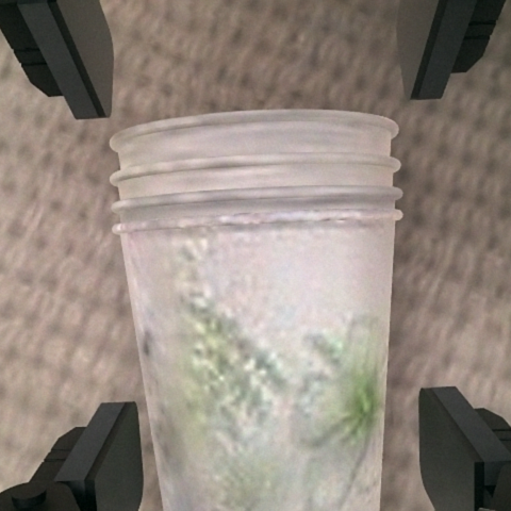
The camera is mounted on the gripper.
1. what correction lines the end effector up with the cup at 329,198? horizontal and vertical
Right: 0.4 in / up: 2.0 in
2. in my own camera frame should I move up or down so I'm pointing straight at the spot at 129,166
Up
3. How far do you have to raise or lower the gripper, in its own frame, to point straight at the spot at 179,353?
Up: 0.7 in
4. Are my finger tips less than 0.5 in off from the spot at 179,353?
No
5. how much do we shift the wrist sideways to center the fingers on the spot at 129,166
Left: 1.3 in
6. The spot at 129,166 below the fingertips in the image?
No
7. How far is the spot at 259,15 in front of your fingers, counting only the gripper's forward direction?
3.6 in
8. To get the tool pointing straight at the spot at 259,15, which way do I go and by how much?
Left: 0.2 in / up: 3.9 in
